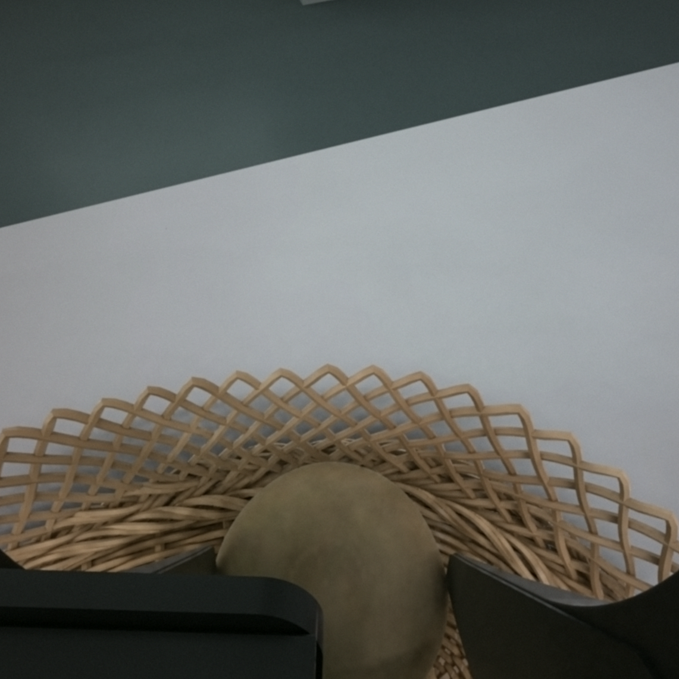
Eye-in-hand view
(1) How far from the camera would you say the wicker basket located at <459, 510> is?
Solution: 181 millimeters
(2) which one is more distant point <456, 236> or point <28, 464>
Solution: point <456, 236>
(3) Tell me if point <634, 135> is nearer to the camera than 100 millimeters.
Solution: no
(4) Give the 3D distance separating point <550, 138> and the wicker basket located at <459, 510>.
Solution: 243 millimeters
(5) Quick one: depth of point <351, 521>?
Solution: 144 millimeters
